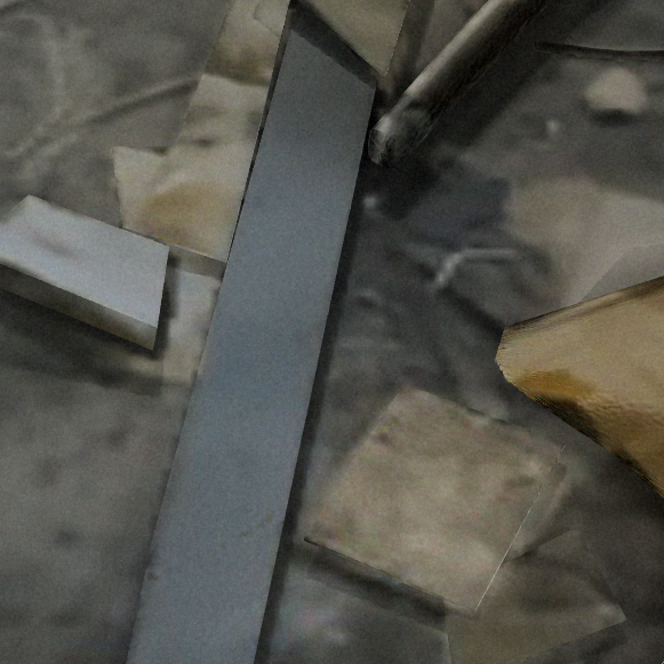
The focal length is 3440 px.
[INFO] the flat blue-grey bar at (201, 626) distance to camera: 62.4 cm
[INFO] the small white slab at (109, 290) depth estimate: 67.7 cm
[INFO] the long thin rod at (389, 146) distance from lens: 71.1 cm
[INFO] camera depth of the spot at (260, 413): 66.1 cm
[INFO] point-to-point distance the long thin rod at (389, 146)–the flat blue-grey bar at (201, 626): 13.1 cm
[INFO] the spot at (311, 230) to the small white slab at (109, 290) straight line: 4.6 cm
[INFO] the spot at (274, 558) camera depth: 63.6 cm
